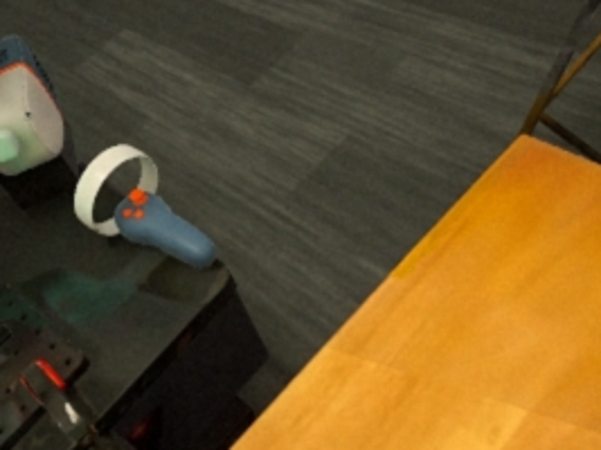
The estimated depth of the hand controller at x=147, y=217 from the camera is 60 cm.
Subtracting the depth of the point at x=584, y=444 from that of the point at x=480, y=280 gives 8 cm.
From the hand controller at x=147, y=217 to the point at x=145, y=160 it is 6 cm.
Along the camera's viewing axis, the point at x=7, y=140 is 57 cm out.
